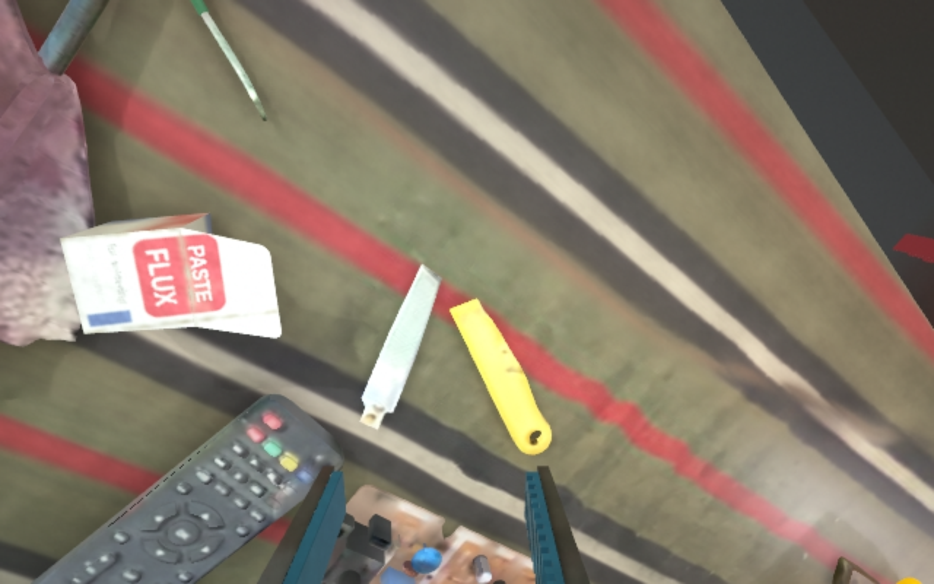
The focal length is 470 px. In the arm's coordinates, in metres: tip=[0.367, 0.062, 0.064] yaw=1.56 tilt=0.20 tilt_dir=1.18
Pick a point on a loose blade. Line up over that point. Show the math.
Loose blade: at (423, 289)
Spot straight below the gripper: (416, 383)
Error right in the picture ≈ 0.005 m
Error up in the picture ≈ 0.045 m
Picture right, in the arm's axes = (cos(yaw), sin(yaw)) = (cos(1.56), sin(1.56)) = (0.011, 1.000)
Picture up, in the arm's axes = (-sin(yaw), cos(yaw)) = (-1.000, 0.011)
Move = error right × picture right + error up × picture up = 0.005 × (0.011, 1.000) + 0.045 × (-1.000, 0.011) = (-0.045, 0.005) m
Target = tip + move = (0.367, 0.062) + (-0.045, 0.005) = (0.322, 0.067) m
Length of the move = √((-0.045)² + 0.005²) = 0.045 m
Lined up before moving (within 0.02 m)? 0.045 ≥ 0.02, so no
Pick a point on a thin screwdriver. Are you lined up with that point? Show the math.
Thin screwdriver: at (240, 73)
Spot straight below the gripper: (416, 383)
Error right in the picture ≈ -0.055 m
Error up in the picture ≈ 0.126 m
Picture right, in the arm's axes = (cos(yaw), sin(yaw)) = (cos(1.56), sin(1.56)) = (0.011, 1.000)
Picture up, in the arm's axes = (-sin(yaw), cos(yaw)) = (-1.000, 0.011)
Move = error right × picture right + error up × picture up = -0.055 × (0.011, 1.000) + 0.126 × (-1.000, 0.011) = (-0.127, -0.054) m
Target = tip + move = (0.367, 0.062) + (-0.127, -0.054) = (0.240, 0.008) m
Length of the move = √((-0.127)² + (-0.054)²) = 0.138 m
Lined up (within 0.02 m)? 0.138 ≥ 0.02, so no
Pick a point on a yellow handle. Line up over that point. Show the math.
Yellow handle: at (518, 412)
Spot straight below the gripper: (416, 383)
Error right in the picture ≈ 0.047 m
Error up in the picture ≈ -0.017 m
Picture right, in the arm's axes = (cos(yaw), sin(yaw)) = (cos(1.56), sin(1.56)) = (0.011, 1.000)
Picture up, in the arm's axes = (-sin(yaw), cos(yaw)) = (-1.000, 0.011)
Move = error right × picture right + error up × picture up = 0.047 × (0.011, 1.000) + (-0.017) × (-1.000, 0.011) = (0.018, 0.047) m
Target = tip + move = (0.367, 0.062) + (0.018, 0.047) = (0.385, 0.109) m
Length of the move = √(0.018² + 0.047²) = 0.050 m
Lined up before moving (within 0.02 m)? 0.050 ≥ 0.02, so no
